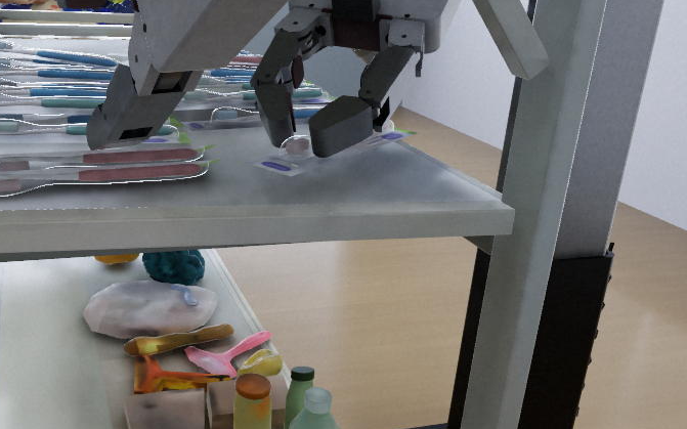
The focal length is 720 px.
* **which nearer the point at (267,382) vs the toothbrush packet seen at (245,119):** the toothbrush packet seen at (245,119)
* **the point at (267,382) / the toothbrush packet seen at (245,119) distance:** 38.1 cm
* **the point at (37,267) depth value:** 148.3 cm
* **Euclidean distance the point at (528,418) to the point at (551,196):** 66.2 cm
* **farther from lens, the point at (112,222) or the point at (177,373):** the point at (177,373)
* **the point at (551,196) distance to camera:** 58.7 cm
* **Distance (the point at (112,222), the point at (37,267)):** 114.1 cm
* **the point at (157,348) z-depth:** 120.7 cm
